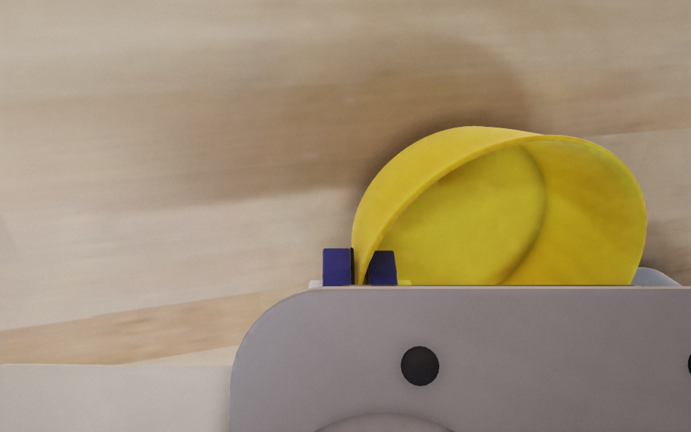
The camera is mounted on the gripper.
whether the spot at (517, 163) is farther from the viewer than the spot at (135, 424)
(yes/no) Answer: Yes
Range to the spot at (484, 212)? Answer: ~197 millimetres
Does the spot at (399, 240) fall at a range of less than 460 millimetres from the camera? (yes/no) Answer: Yes
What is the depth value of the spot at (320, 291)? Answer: ~66 millimetres
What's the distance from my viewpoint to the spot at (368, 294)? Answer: ~66 millimetres
